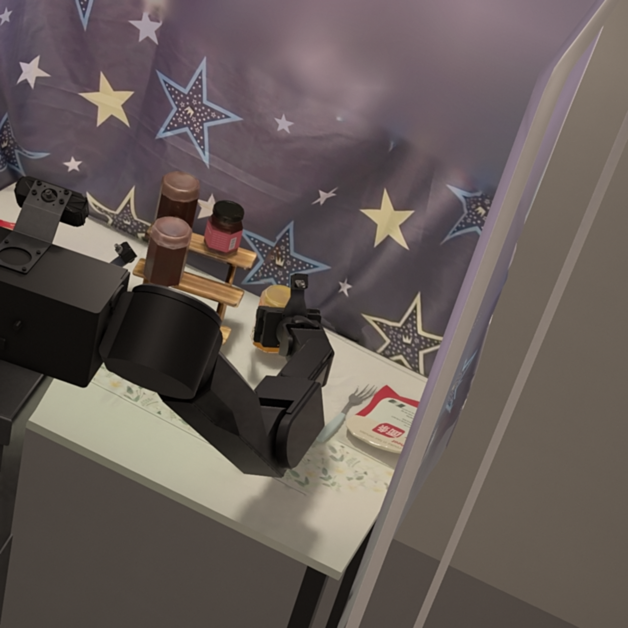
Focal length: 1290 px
Along the camera's viewing axis, the fork @ (335, 422) is 2.25 metres out.
Along the camera's viewing axis, the small jar @ (224, 233) is 2.29 metres out.
Along the camera's viewing axis, the wooden tiered shelf @ (198, 285) is 2.32 metres out.
Along the camera's viewing axis, point (81, 112) is 2.50 metres out.
Along the camera's viewing axis, the dark reddish-brown jar @ (159, 267) is 2.27 metres out.
Along the camera's viewing axis, point (70, 315) is 1.53 metres out.
